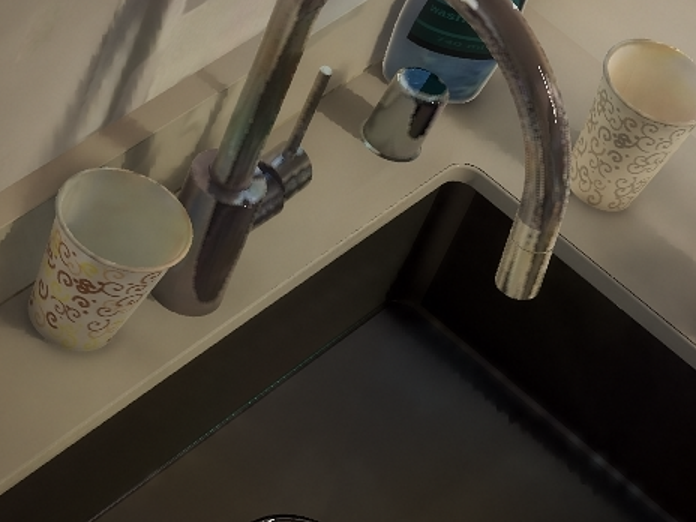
Estimate how far from the lens the surface at x=371, y=431 is. Report lengths in metres. Just the number. -> 2.2
Estimate how far from the lens the patterned paper cup at x=87, y=243 is. Report lengths in metres. Just the number. -> 1.9
Estimate how far from the lens the metal faucet handle at x=288, y=159 is. Report lengths in metres. Just the number. -> 2.0
Estimate how far from the lens the chrome faucet spout at x=530, y=78 is. Report lengths in metres. Just the number. -> 1.7
Estimate how far from the lens the surface at x=558, y=519 is. Report lengths in metres. Just the number. -> 2.2
Estimate how far from the lens the surface at x=227, y=417 is. Report lengths in metres. Just the number. -> 2.1
Estimate the real-world distance between the metal faucet handle at x=288, y=159 and the chrome faucet spout at x=530, y=78. Report lengths in metres. Just the number. -> 0.3
